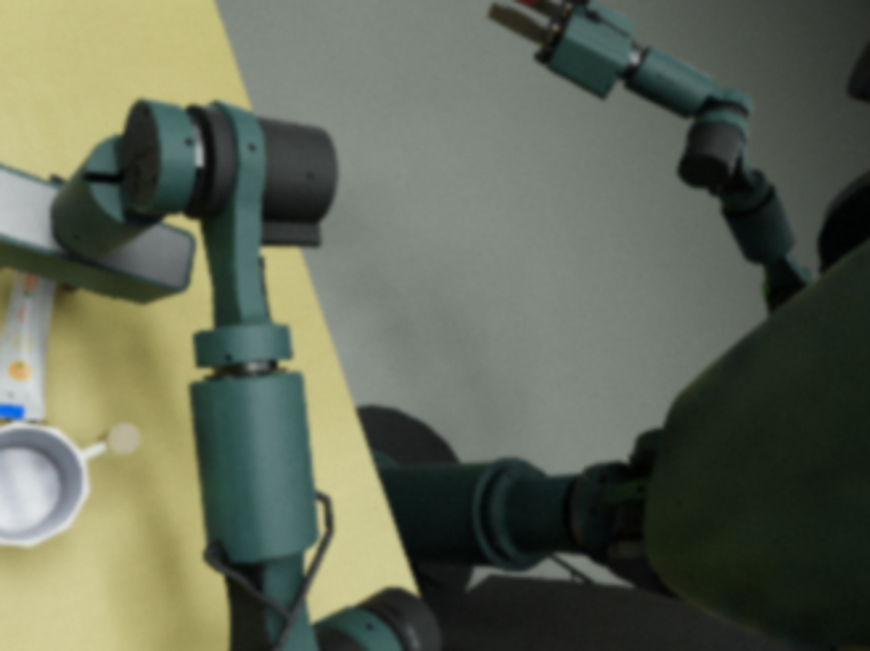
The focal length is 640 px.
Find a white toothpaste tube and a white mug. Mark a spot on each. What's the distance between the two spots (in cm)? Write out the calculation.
White toothpaste tube: at (19, 390), depth ≈ 50.9 cm
White mug: at (33, 464), depth ≈ 52.0 cm
Gap across the image ≈ 6.1 cm
Depth gap = 52.0 - 50.9 = 1.1 cm
Total distance = sqrt(gap across the image^2 + depth gap^2) = sqrt(6.1^2 + 1.1^2) = 6.2 cm
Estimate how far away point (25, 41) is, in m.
0.581
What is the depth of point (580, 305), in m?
2.085
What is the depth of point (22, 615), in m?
0.509
